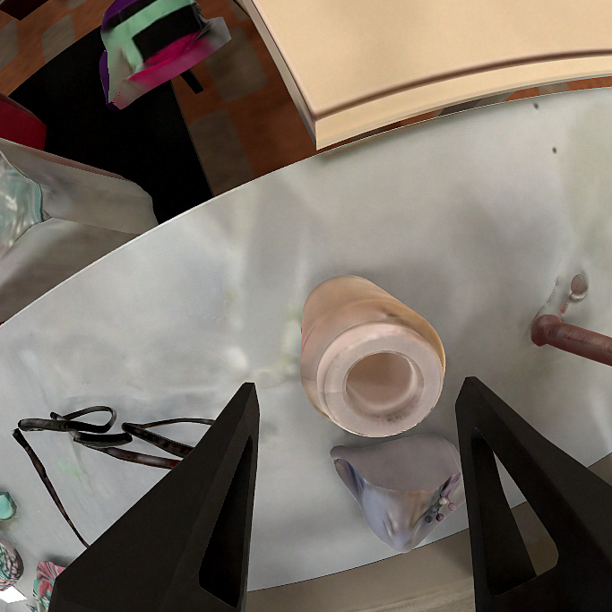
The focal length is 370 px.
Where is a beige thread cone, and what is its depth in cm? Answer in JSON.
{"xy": [381, 374], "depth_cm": 11.2}
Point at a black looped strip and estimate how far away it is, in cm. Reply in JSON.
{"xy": [176, 450], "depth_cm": 15.8}
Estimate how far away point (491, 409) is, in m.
0.08
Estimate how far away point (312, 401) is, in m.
0.10
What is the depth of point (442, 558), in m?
0.23
